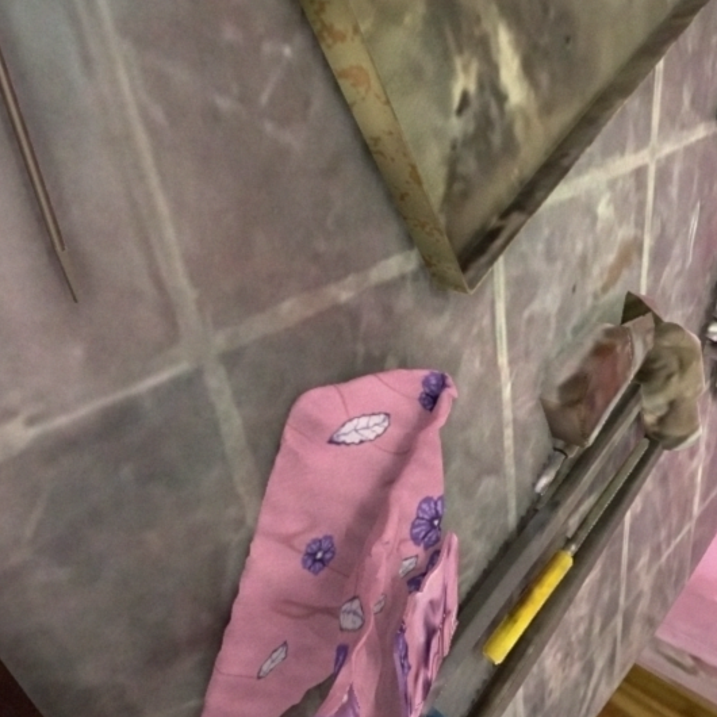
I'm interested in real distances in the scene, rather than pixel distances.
The straight-line distance between the spot at pixel <620, 402> and the spot at pixel <617, 502> is 7.1 centimetres.
Of the spot at pixel <670, 325> and the shallow metal tray located at <464, 26>, the one farther from the camera is the spot at pixel <670, 325>.
A straight line from the pink patterned cloth located at <352, 445> to the shallow metal tray located at <464, 26> would be 14.9 centimetres long.
From where the picture was taken, the pink patterned cloth located at <352, 445> is about 19.1 centimetres away.
